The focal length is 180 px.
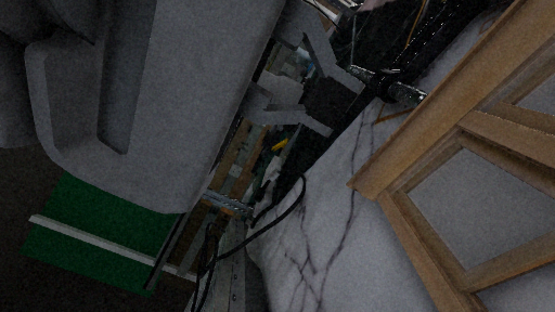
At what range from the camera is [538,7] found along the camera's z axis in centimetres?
8.3

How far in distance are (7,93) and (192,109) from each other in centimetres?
6.6

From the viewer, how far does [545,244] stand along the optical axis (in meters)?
0.060

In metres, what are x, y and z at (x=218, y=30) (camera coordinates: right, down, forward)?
(-0.022, -0.046, 0.066)

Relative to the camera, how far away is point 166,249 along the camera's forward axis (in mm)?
1183

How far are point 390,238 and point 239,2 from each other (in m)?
0.155

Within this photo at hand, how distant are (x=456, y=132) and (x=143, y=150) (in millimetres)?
167

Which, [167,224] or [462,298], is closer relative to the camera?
[462,298]

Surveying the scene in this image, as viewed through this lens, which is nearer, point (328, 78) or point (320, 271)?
point (328, 78)

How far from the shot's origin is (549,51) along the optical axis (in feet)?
0.262

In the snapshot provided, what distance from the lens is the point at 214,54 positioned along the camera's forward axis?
0.069 m

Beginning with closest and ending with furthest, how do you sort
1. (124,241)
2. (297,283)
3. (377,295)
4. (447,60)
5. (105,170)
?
(105,170) → (377,295) → (447,60) → (297,283) → (124,241)

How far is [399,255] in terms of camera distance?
11.3cm

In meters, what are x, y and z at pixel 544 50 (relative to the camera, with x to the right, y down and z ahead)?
(0.118, -0.047, 0.080)

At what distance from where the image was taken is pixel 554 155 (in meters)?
0.064

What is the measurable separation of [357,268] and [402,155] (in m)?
0.090

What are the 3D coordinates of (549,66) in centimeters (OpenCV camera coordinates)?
(11.9, -3.9, 7.9)

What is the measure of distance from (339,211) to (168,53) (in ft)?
0.615

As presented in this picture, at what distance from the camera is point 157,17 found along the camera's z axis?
0.066m

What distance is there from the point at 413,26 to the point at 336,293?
1.024 feet

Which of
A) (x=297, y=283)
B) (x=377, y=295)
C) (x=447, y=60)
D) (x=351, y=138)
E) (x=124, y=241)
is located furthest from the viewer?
(x=124, y=241)

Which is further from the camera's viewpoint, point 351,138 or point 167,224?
point 167,224

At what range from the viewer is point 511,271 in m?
0.065
